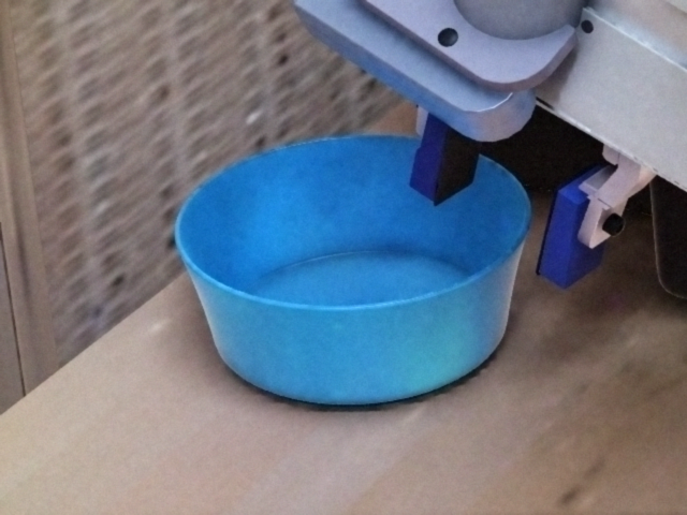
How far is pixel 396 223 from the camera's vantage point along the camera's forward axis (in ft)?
3.004

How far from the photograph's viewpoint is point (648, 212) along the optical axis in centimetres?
93.6

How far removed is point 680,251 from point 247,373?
0.496 feet

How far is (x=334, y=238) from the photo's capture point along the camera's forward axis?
919 millimetres

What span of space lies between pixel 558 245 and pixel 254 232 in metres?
0.150

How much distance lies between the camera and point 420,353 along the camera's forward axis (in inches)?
32.63

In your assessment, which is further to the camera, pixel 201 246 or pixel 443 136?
pixel 201 246

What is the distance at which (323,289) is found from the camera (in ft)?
2.959

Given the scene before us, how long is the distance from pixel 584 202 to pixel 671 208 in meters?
0.089

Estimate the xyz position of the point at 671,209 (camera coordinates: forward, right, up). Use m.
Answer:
(0.861, 0.109, 0.016)

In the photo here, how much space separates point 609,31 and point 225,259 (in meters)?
0.212

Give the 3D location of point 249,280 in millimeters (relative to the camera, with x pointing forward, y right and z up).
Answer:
(906, -33, -8)

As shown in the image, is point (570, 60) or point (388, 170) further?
point (388, 170)

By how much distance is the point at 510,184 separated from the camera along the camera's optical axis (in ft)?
2.873

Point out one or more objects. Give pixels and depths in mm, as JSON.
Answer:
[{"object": "blue bowl", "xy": [300, 245], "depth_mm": 916}]

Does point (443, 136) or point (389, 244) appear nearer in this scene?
point (443, 136)

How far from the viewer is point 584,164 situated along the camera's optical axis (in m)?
0.940

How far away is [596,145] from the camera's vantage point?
0.931m
